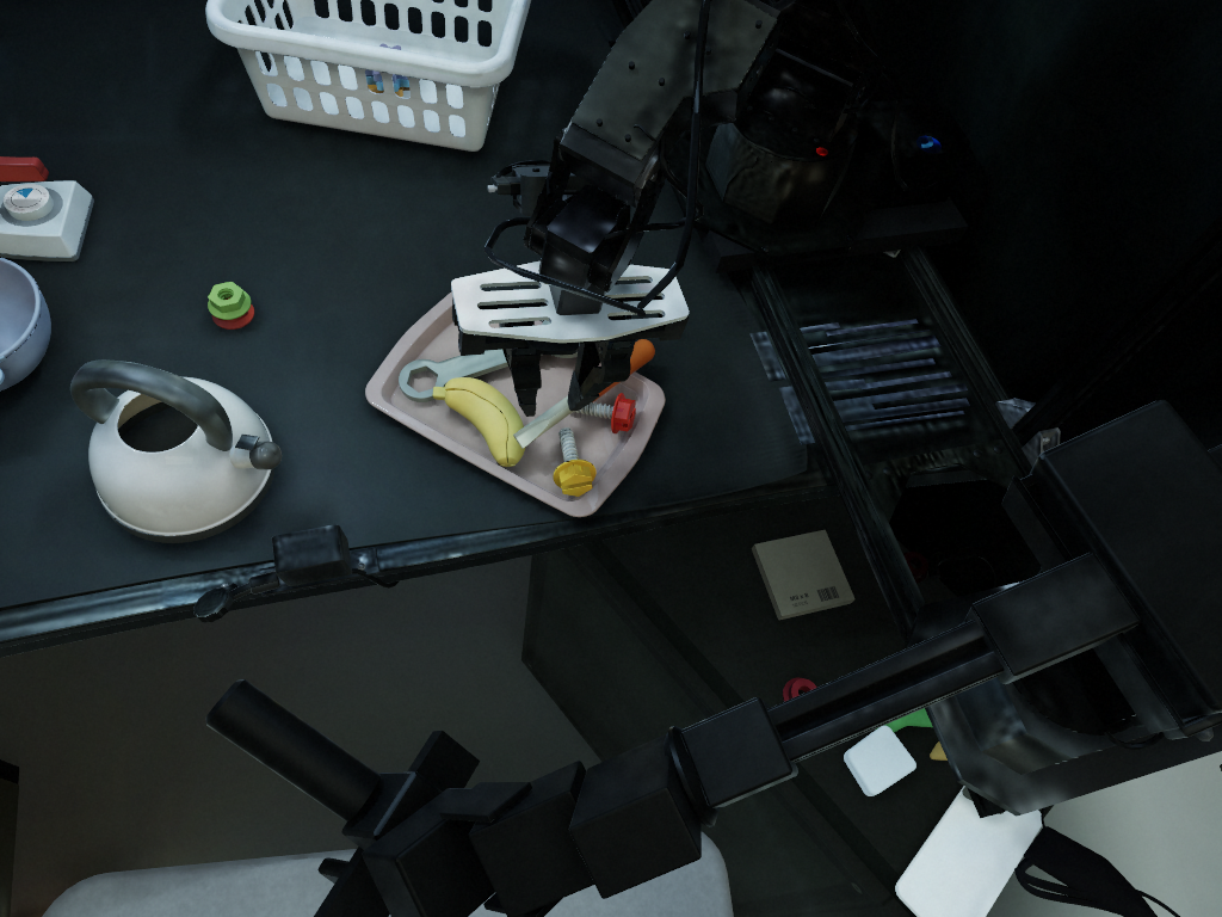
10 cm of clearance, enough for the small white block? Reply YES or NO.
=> YES
